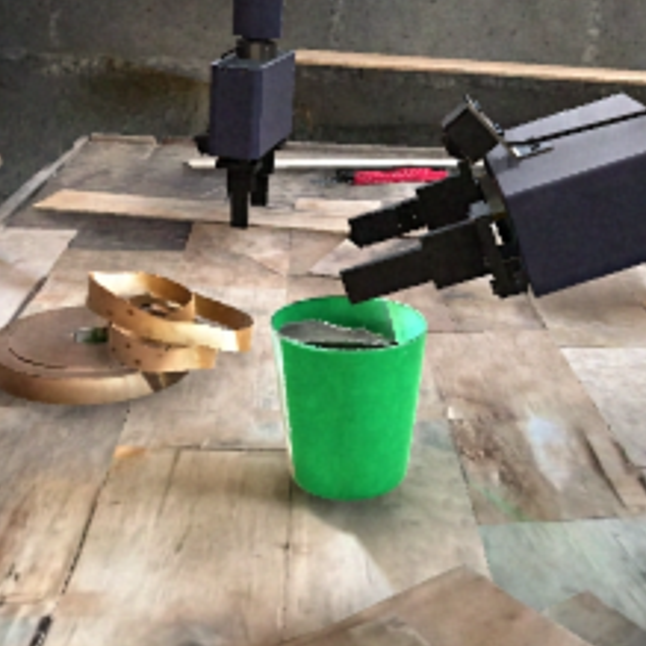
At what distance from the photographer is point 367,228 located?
0.54 metres

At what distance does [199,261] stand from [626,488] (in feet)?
1.52

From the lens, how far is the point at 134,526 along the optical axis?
0.54 m

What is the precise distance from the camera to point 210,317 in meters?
0.79

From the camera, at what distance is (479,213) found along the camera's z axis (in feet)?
1.41

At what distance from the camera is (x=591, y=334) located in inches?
30.63

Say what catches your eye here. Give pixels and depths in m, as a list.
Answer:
- green cup [343, 414]: 0.531 m

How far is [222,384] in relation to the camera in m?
0.69

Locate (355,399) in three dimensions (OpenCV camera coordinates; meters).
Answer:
(0.017, 0.037, 0.527)

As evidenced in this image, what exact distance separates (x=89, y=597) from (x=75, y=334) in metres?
0.26

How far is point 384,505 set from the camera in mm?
556

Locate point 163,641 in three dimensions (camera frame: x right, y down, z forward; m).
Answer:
(-0.063, 0.128, 0.458)

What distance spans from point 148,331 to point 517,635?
34.1 cm

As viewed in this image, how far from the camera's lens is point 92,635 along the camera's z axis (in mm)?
461
